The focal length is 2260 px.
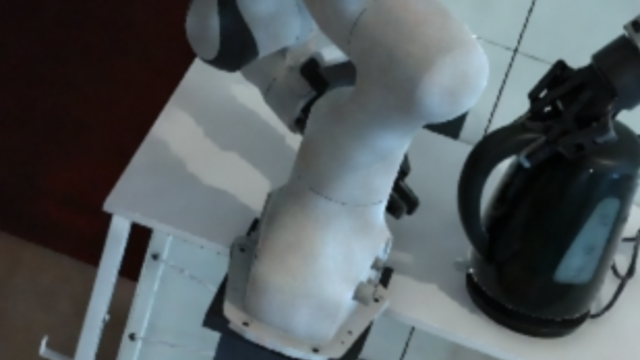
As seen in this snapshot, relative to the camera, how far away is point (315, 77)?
2.598 metres

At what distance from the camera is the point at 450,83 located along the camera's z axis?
7.441 ft

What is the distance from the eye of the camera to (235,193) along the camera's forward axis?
2655 millimetres

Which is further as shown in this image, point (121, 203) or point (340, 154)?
point (121, 203)

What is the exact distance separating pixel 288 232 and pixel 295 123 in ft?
0.838

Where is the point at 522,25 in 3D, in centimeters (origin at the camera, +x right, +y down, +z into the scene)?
(25.1, -19.1, 279.2)

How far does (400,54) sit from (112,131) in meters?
1.370

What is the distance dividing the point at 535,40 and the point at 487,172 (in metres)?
0.376

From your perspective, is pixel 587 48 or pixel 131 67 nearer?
pixel 587 48

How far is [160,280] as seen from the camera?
3118mm

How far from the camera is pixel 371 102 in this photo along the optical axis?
2326mm

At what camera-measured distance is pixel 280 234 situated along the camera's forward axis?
2.434m

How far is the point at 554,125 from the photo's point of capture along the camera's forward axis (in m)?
2.489

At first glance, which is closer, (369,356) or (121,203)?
(121,203)

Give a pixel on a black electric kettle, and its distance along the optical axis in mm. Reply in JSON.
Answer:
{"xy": [535, 272], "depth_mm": 2519}

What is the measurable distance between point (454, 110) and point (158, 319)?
3.179 ft

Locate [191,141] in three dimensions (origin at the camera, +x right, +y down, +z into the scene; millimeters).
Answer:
(-155, -46, 2720)

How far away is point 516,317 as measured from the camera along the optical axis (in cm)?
257.0
